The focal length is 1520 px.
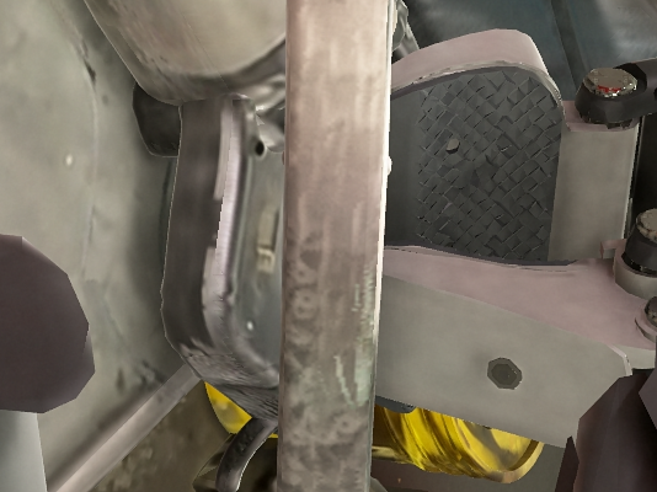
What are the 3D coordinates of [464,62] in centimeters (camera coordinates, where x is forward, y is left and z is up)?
(22.0, -2.0, 2.7)

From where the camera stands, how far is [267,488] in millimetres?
1748

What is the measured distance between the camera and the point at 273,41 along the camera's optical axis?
0.45m

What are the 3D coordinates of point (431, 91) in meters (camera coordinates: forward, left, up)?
(0.215, -0.015, 0.022)

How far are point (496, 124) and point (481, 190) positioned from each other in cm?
1.1

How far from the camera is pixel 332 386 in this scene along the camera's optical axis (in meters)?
0.20

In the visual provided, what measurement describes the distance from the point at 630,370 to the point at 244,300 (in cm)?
27.2

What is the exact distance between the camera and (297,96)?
0.591 feet

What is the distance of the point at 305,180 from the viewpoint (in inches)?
7.26

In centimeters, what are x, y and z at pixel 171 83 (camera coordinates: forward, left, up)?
(47.2, 4.9, 5.1)

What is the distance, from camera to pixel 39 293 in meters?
0.09

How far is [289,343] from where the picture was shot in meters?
0.20

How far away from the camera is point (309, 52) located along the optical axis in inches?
6.95

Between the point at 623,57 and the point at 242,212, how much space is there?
0.16 m

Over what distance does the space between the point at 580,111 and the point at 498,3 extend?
332 millimetres

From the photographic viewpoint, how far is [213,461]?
70.34 inches

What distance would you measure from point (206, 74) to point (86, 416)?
11.4 cm
